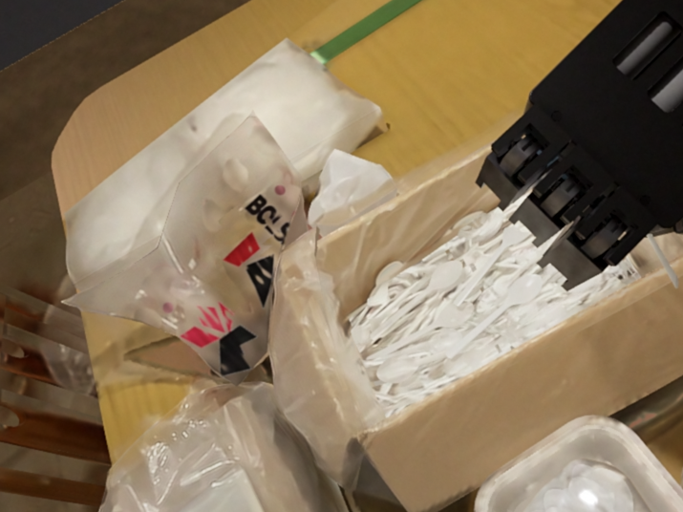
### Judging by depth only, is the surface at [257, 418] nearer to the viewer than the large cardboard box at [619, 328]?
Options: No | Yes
No

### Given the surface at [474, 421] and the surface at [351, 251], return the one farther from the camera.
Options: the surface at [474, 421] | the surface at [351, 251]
the surface at [351, 251]

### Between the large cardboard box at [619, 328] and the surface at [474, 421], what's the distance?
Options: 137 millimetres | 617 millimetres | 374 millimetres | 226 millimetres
137 millimetres

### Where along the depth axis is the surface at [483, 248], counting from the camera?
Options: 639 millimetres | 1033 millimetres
639 millimetres

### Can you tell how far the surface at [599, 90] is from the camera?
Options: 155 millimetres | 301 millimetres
301 millimetres

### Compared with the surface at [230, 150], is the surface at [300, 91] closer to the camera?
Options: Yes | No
No

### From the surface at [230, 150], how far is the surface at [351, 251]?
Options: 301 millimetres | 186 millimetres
186 millimetres

